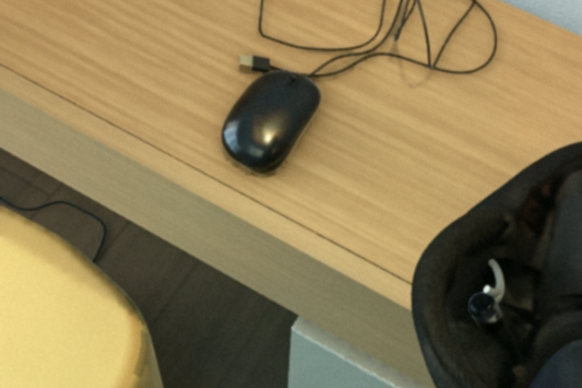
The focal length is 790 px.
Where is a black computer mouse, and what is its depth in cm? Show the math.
Location: (266, 147)
Endpoints: (238, 98), (300, 137)
Apparent size = √((300 − 238)² + (137 − 98)²) = 73 px
Physical size ≈ 6.7 cm
Depth = focal length × physical size ÷ apparent size = 790 × 6.7 ÷ 73 = 72.5 cm
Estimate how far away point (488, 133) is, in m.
0.75
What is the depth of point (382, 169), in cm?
71.4
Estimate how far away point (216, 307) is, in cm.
147.1
